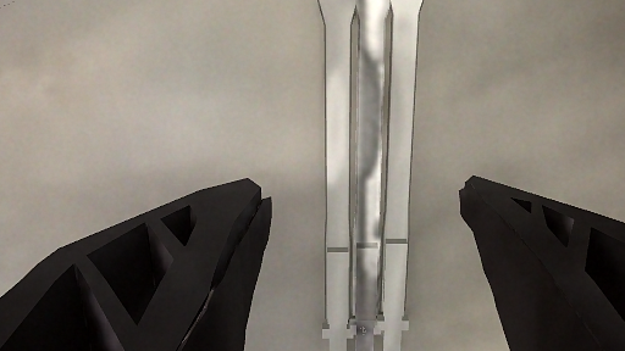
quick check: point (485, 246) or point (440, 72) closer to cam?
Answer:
Point (485, 246) is closer to the camera.
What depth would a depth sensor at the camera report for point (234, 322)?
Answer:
I'd say 9.1cm.
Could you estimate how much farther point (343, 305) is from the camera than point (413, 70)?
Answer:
Something like 2.2cm.
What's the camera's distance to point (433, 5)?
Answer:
12.7cm or so.
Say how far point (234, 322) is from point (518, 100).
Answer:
Roughly 7.4cm in a straight line.
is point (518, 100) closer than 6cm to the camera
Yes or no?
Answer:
no
